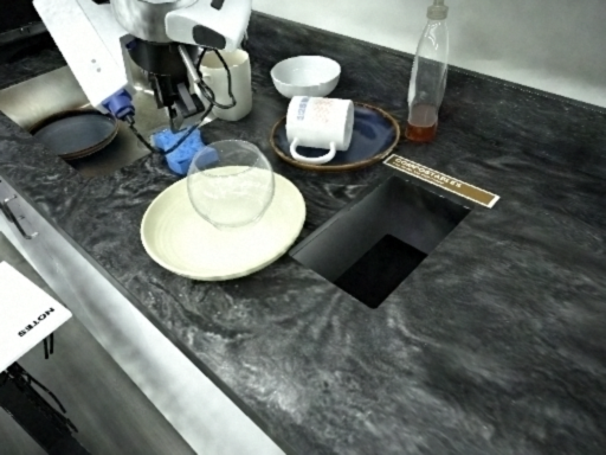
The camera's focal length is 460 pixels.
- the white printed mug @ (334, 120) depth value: 72 cm
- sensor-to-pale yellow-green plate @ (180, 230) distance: 66 cm
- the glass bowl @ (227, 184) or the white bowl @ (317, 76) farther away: The white bowl
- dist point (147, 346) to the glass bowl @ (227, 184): 37 cm
